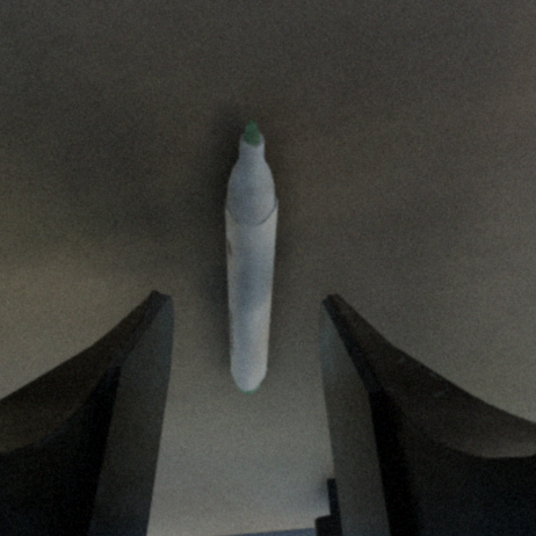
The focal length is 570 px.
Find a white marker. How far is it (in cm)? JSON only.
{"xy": [251, 343], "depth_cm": 17.0}
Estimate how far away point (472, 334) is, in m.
0.19
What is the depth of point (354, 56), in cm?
11.0
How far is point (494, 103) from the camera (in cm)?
11.9
